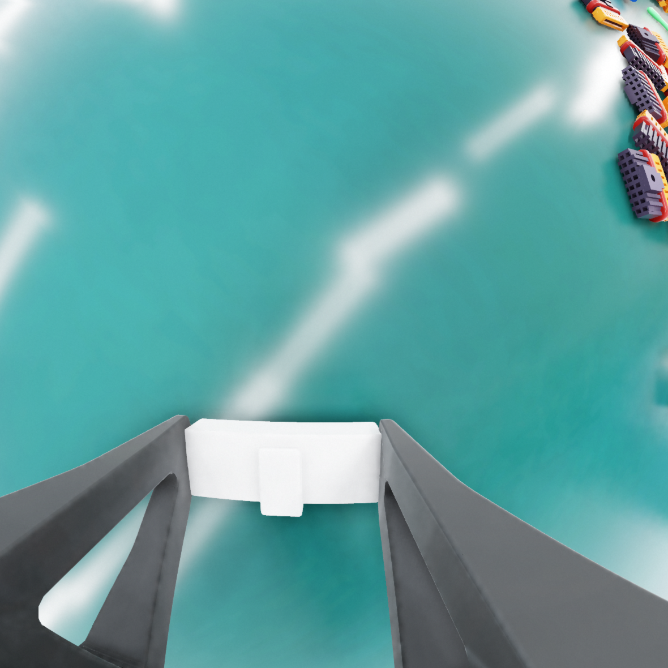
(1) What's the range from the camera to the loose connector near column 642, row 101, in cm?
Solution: approx. 10.5 cm
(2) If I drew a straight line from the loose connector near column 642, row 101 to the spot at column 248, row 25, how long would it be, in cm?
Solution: approx. 20.7 cm
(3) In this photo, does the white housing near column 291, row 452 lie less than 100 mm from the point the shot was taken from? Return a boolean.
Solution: true
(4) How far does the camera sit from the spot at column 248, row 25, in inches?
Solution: approx. 3.9 in
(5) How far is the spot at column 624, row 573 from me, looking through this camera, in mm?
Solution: approx. 114 mm
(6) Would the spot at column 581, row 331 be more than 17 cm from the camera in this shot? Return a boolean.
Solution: false
